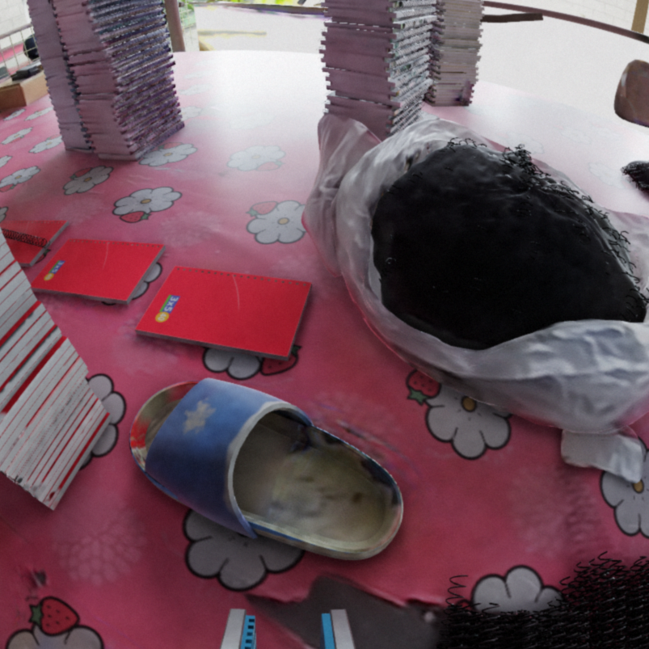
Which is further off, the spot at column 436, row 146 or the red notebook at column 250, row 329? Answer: The spot at column 436, row 146.
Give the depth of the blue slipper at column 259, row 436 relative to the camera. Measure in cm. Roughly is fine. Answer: Approx. 26 cm.
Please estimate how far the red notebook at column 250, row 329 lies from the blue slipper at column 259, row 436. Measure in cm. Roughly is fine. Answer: Approx. 9 cm.
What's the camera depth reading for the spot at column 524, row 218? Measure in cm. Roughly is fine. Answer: Approx. 28 cm.
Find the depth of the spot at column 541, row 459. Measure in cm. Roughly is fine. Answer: Approx. 26 cm.
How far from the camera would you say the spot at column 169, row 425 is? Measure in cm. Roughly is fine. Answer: Approx. 23 cm.
